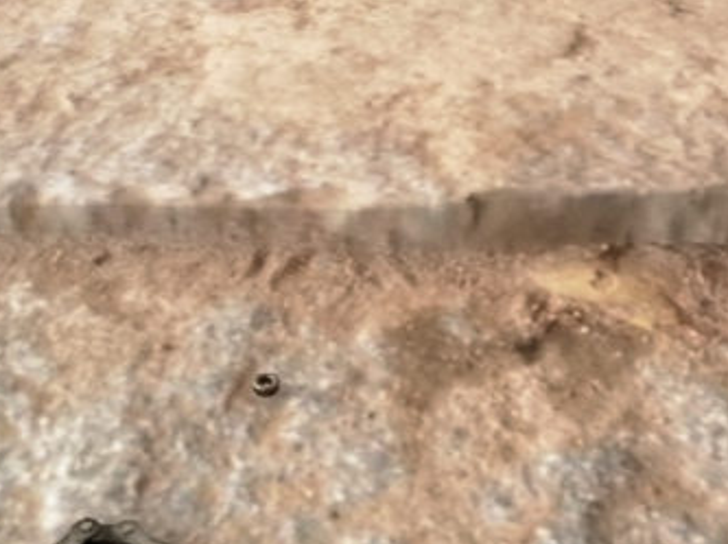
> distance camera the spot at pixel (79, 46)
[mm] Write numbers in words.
Five hundred ninety-five millimetres.
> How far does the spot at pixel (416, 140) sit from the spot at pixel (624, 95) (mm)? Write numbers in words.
Eighty-eight millimetres.
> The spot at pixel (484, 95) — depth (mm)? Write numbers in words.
Five hundred thirty-six millimetres.
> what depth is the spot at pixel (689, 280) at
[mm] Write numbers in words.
Four hundred eighty-six millimetres.
